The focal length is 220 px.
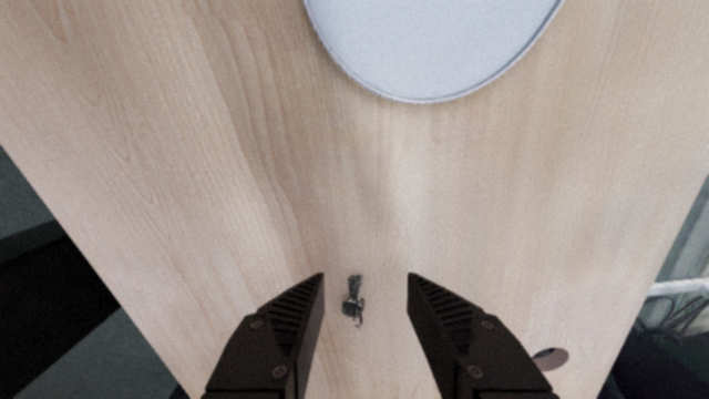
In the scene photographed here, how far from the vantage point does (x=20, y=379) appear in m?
0.262

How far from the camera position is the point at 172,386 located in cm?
134.1

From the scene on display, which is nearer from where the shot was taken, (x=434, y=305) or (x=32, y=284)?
(x=434, y=305)

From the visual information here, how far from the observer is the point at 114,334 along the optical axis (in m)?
1.160

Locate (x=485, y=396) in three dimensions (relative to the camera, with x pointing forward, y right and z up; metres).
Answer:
(0.062, 0.038, -0.057)

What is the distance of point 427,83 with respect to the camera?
0.152 m

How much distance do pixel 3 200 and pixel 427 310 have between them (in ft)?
5.342

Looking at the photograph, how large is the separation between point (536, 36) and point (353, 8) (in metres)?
0.119

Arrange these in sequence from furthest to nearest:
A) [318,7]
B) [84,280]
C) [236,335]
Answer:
[84,280], [318,7], [236,335]

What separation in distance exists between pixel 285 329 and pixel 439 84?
0.173 meters

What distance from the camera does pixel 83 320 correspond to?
12.77 inches

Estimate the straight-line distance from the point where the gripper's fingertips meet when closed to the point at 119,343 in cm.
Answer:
182.6

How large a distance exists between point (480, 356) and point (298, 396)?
65 mm

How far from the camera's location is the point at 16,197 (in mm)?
858

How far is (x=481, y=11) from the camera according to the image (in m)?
0.136

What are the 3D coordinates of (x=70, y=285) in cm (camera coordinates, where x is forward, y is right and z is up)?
(31.6, -41.7, -12.6)

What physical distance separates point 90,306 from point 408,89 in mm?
542

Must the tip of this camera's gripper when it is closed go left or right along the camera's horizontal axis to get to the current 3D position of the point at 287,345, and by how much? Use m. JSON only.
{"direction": "left", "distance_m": 0.033}

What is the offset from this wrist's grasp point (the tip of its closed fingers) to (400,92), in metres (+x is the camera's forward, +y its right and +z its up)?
(0.011, 0.026, 0.136)

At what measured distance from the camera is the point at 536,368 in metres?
0.071

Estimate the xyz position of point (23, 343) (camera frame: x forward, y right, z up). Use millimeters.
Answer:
(268, -412, -179)

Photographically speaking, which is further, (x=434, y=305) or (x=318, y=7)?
(x=318, y=7)

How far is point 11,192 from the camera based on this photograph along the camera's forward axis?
84.9cm

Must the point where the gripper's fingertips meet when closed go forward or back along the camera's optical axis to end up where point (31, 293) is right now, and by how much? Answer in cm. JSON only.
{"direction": "forward", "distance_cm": 13.7}

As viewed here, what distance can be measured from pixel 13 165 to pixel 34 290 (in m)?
1.038

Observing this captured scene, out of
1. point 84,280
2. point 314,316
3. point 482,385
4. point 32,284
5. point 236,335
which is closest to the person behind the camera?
point 482,385
